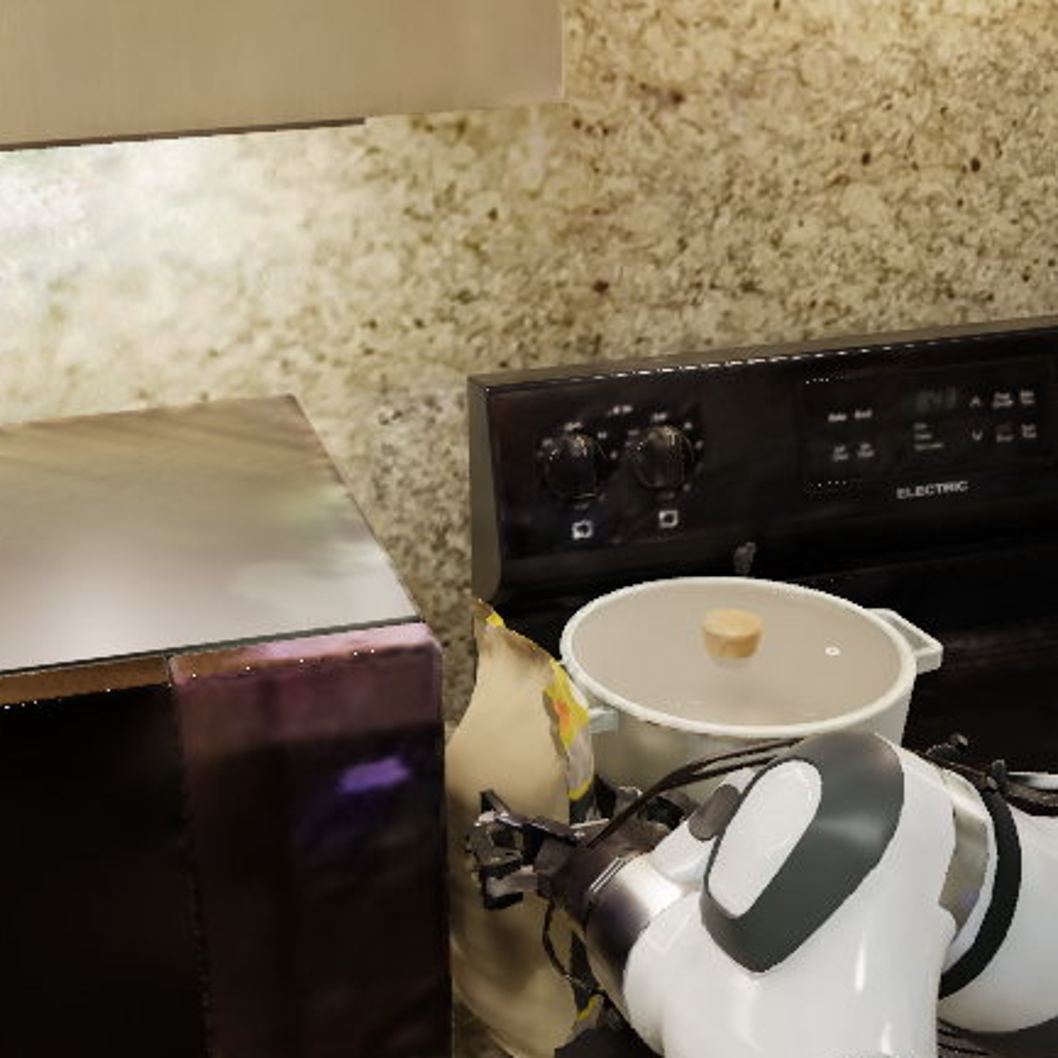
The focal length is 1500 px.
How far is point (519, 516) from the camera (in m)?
1.198
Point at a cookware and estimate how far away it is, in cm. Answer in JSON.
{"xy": [734, 646], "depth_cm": 107.5}
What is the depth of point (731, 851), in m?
0.638
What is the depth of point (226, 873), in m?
0.793
